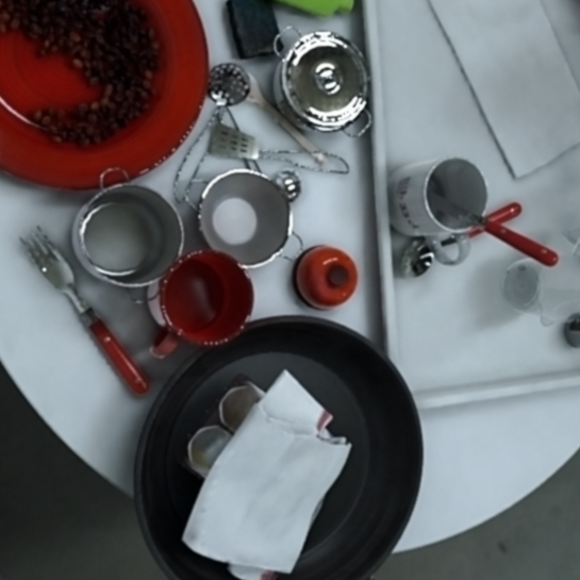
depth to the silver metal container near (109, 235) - 34.8 inches.
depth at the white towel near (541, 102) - 41.6 inches.
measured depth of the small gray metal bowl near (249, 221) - 36.5 inches.
